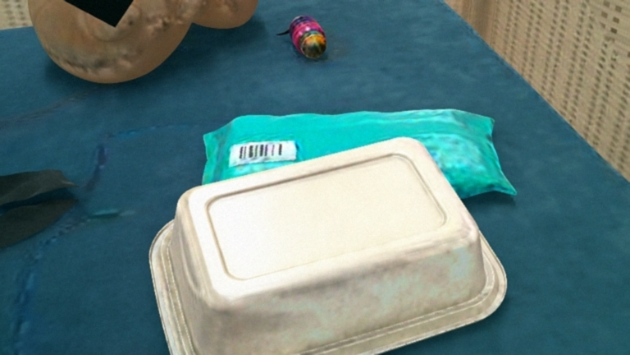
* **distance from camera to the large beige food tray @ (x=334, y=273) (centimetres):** 35.6
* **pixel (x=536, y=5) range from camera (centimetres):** 119.2
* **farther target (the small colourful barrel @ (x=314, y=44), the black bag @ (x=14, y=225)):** small colourful barrel
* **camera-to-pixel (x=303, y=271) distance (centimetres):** 35.6
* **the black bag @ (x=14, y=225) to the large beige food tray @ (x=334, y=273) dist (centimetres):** 24.1
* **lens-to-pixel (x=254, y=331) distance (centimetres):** 35.6
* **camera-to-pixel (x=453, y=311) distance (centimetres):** 38.8
